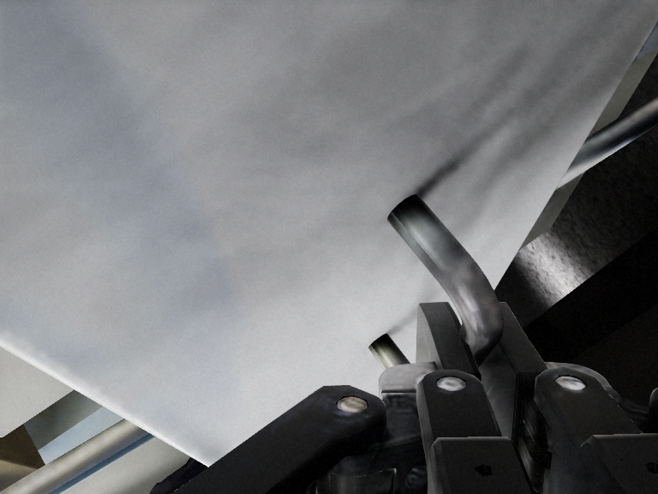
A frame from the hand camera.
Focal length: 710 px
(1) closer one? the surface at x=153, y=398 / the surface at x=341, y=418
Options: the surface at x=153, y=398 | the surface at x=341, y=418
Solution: the surface at x=341, y=418
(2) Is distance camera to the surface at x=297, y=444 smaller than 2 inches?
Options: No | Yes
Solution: No
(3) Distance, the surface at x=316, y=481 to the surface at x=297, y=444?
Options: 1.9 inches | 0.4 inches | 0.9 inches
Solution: 0.9 inches
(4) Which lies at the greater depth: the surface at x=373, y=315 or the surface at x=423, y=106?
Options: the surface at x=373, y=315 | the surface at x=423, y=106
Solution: the surface at x=373, y=315
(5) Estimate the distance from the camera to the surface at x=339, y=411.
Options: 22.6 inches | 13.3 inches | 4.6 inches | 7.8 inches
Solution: 4.6 inches
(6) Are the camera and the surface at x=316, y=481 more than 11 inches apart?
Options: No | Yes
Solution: No
